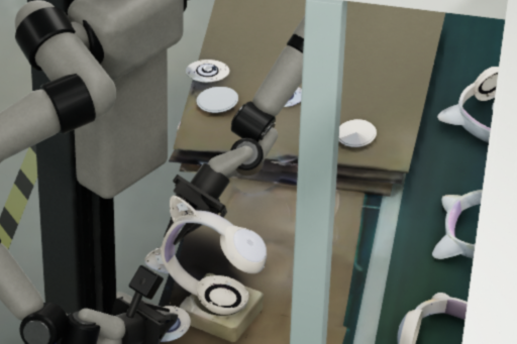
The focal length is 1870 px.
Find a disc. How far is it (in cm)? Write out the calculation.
Location: (213, 103)
Edges: (197, 99), (238, 99)
Span in the image = 238 - 197 = 41 px
Physical span ≈ 8.1 cm
Distance from the camera = focal length × physical span / span in the image = 1870 × 8.1 / 41 = 369.4 cm
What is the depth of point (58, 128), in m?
3.039
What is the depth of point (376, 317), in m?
3.286
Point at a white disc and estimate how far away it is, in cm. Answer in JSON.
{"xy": [356, 137], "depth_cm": 361.8}
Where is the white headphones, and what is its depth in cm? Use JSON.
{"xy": [250, 257], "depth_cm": 315.1}
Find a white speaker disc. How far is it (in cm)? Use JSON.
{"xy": [176, 334], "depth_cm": 313.5}
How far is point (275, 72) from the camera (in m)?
3.279
